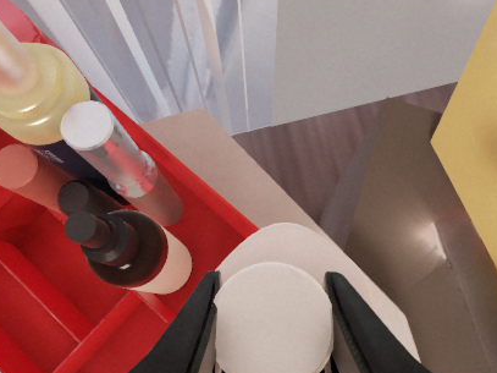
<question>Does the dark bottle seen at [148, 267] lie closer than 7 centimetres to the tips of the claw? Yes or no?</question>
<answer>no</answer>
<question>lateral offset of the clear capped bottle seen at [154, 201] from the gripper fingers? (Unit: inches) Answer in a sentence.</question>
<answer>Relative to the jaws, the side-to-side position of the clear capped bottle seen at [154, 201] is 2.7 inches to the left.</answer>
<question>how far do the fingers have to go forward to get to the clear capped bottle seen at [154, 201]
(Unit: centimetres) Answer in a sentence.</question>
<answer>Projected onto the approach axis, the distance from the fingertips to the clear capped bottle seen at [154, 201] comes to 14.9 centimetres.</answer>
